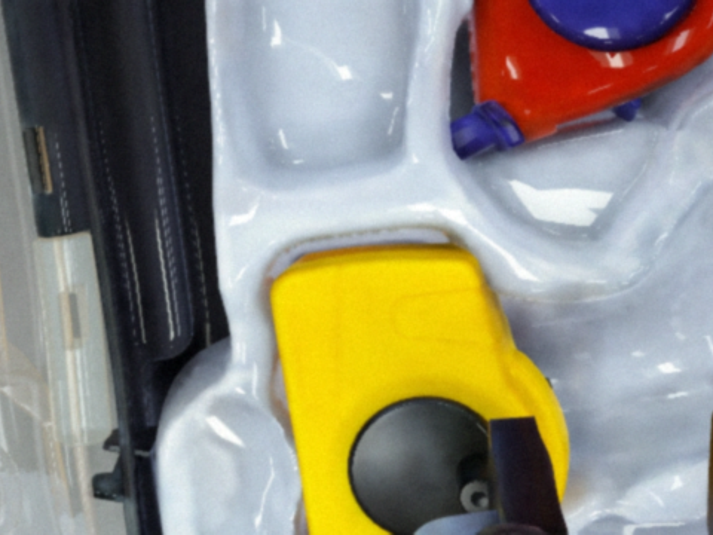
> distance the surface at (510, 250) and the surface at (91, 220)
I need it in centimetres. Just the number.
8.0
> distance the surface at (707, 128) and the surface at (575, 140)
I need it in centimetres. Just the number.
2.6
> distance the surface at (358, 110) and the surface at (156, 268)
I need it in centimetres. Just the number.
5.3
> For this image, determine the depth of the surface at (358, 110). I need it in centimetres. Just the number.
21.0
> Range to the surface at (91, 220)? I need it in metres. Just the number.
0.209
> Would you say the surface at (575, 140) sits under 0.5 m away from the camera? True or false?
true
